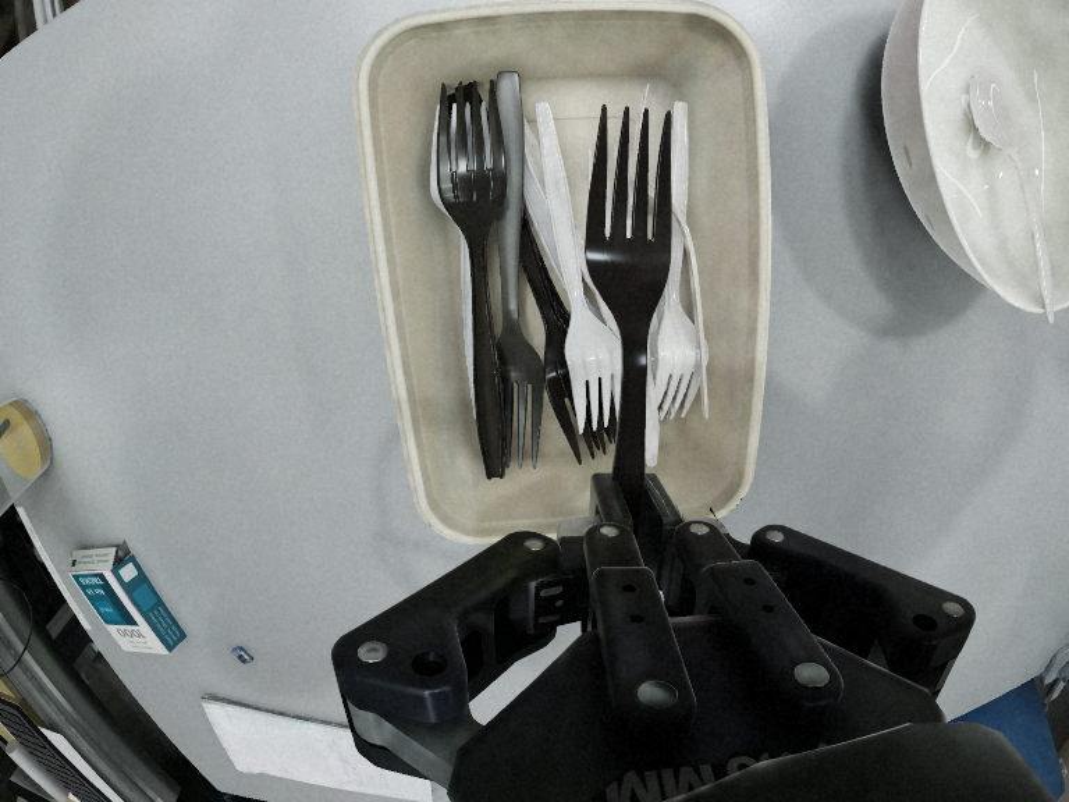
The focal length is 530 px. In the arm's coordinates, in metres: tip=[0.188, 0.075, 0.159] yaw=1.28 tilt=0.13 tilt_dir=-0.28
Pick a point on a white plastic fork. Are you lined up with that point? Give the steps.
White plastic fork: at (602, 358)
Spot straight below the gripper: (596, 413)
Error right in the picture ≈ 0.000 m
Error up in the picture ≈ 0.027 m
Picture right, in the arm's axes = (cos(yaw), sin(yaw)) = (cos(1.28), sin(1.28)) = (0.287, 0.958)
Picture up, in the arm's axes = (-sin(yaw), cos(yaw)) = (-0.958, 0.287)
Move = error right · picture right + error up · picture up = 0.000 · (0.287, 0.958) + 0.027 · (-0.958, 0.287) = (-0.026, 0.008) m
New position = tip + move = (0.188, 0.075) + (-0.026, 0.008) = (0.162, 0.083) m
Distance to move = √((-0.026)² + 0.008²) = 0.027 m
Lined up (within 0.02 m)? 0.027 ≥ 0.02, so no
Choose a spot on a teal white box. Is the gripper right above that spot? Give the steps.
Teal white box: at (113, 577)
Spot straight below the gripper: (596, 413)
Error right in the picture ≈ -0.329 m
Error up in the picture ≈ -0.141 m
Picture right, in the arm's axes = (cos(yaw), sin(yaw)) = (cos(1.28), sin(1.28)) = (0.287, 0.958)
Picture up, in the arm's axes = (-sin(yaw), cos(yaw)) = (-0.958, 0.287)
Move = error right · picture right + error up · picture up = -0.329 · (0.287, 0.958) + (-0.141) · (-0.958, 0.287) = (0.041, -0.356) m
New position = tip + move = (0.188, 0.075) + (0.041, -0.356) = (0.229, -0.281) m
Distance to move = √(0.041² + (-0.356)²) = 0.358 m
Lined up (within 0.02 m)? 0.358 ≥ 0.02, so no
